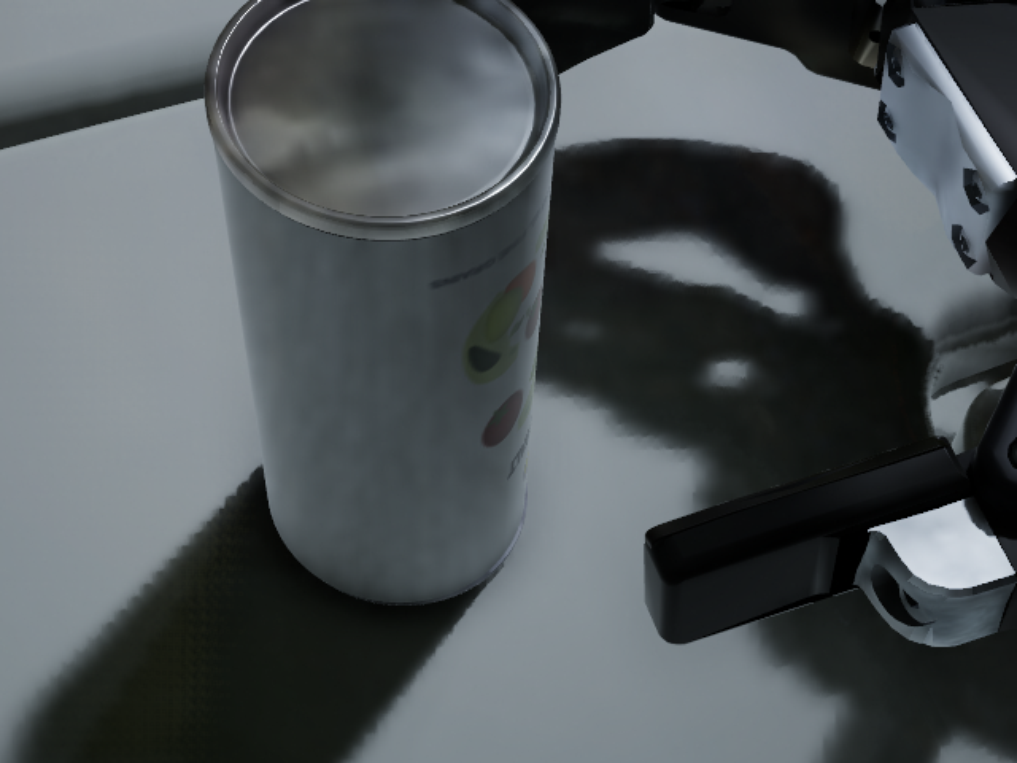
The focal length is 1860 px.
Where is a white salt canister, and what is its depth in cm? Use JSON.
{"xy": [393, 248], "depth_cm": 20.5}
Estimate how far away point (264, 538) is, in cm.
28.8
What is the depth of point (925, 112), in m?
0.247
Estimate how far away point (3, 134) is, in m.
0.339
